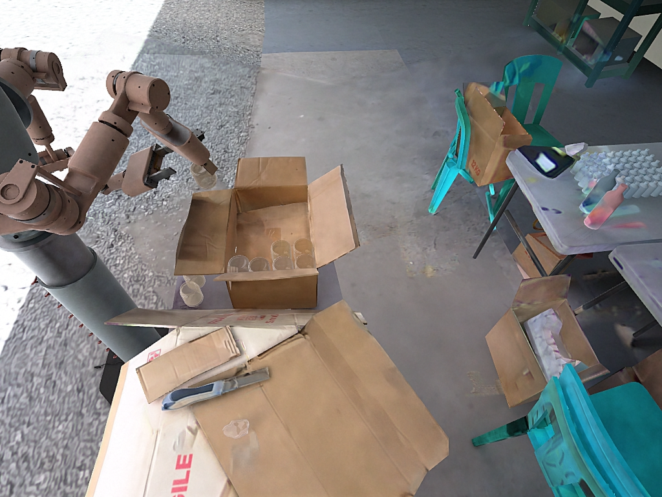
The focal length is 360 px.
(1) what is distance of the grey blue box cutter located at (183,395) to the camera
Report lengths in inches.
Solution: 28.7 inches
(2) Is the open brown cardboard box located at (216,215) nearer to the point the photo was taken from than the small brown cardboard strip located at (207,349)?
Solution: No
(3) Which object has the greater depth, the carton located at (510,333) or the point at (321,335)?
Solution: The carton located at (510,333)
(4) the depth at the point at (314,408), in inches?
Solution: 29.5 inches
